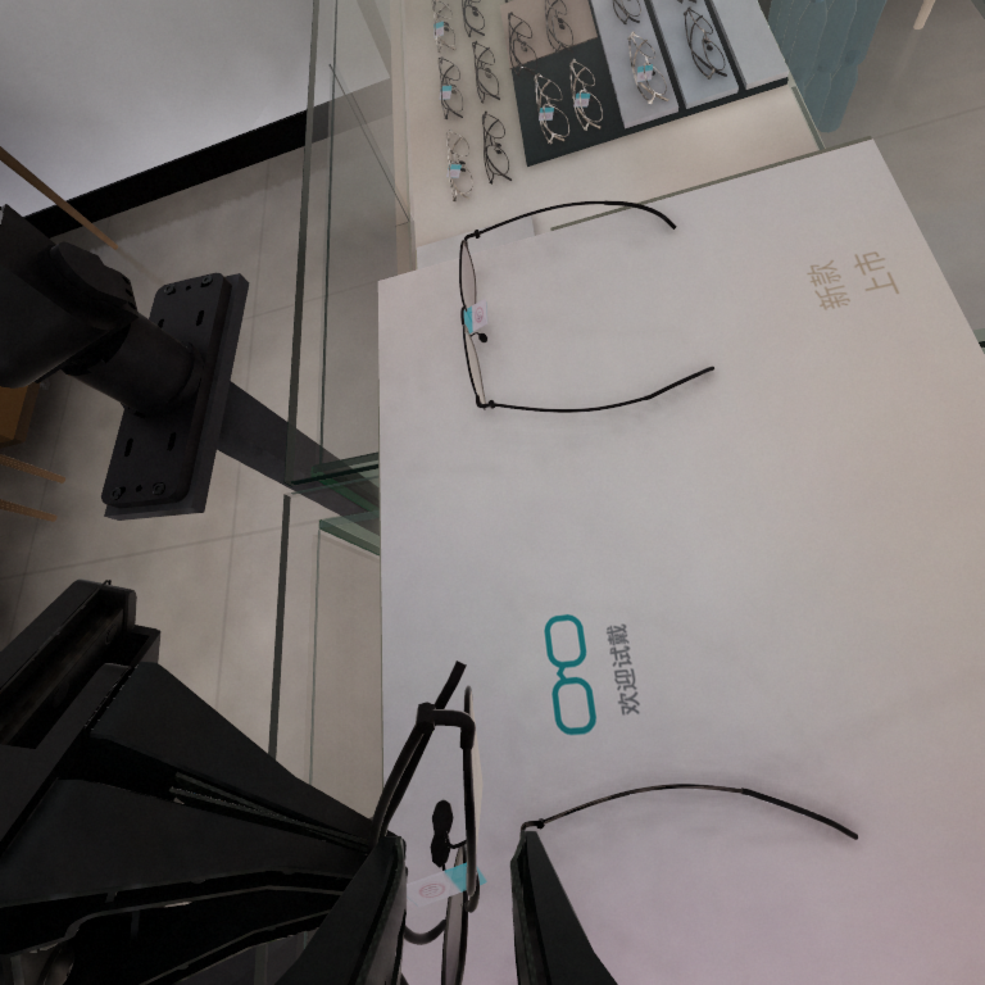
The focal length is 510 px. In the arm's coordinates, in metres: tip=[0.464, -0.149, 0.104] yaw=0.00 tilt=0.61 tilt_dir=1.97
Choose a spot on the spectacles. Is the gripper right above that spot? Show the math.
Spectacles: pixel (457, 890)
Where the gripper would land: (470, 863)
Error right in the image: about -0.013 m
Error up in the image: about -0.015 m
Image right, in the arm's axes = (cos(yaw), sin(yaw)) = (cos(0.00), sin(0.00)) = (1.000, 0.000)
Image up, in the arm's axes = (-sin(yaw), cos(yaw)) = (0.000, 1.000)
Move = error right * image right + error up * image up = -0.013 * (1.000, 0.000) + (-0.015) * (0.000, 1.000) = (-0.013, -0.015) m
Goal = tip + move = (0.464, -0.149) + (-0.013, -0.015) = (0.451, -0.164) m
Distance to move = sqrt((-0.013)^2 + (-0.015)^2) = 0.01985 m
Lined up (within 0.02 m)? 0.01985 < 0.02, so yes
